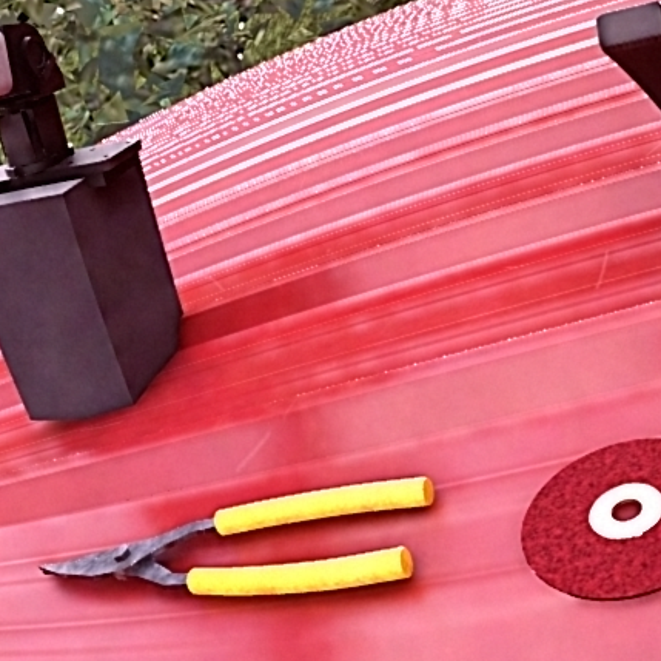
[request] Estimate the camera's range to the cutting disc seen at column 572, row 501.
a: 23.9cm b: 35.5cm c: 16.1cm d: 52.7cm
[reply] b
[request] quick q: pixel column 33, row 37 under 50cm from the cam?
a: Yes b: No
[reply] b
[request] I need to know: is pixel column 407, row 228 over 40cm from the camera?
a: No b: Yes
[reply] b
[request] Pixel column 242, row 604 or pixel column 119, row 188, which one's closer?
a: pixel column 119, row 188 b: pixel column 242, row 604
[reply] b
[request] How far is pixel column 105, row 581 from me, looking through this camera?
a: 29.2cm b: 80.2cm c: 48.4cm d: 132.9cm
[reply] c
[request] What's the range from the camera to pixel column 70, row 193?
a: 117.4cm b: 64.4cm
[reply] b
[request] How far is pixel column 70, row 193 to the cutting disc seen at column 572, row 501?
a: 23.2cm b: 103.8cm c: 49.1cm
[reply] c
[request] what's the real distance pixel column 119, row 188 to pixel column 242, row 604
a: 45.1cm b: 10.5cm c: 21.8cm d: 5.1cm
[reply] a
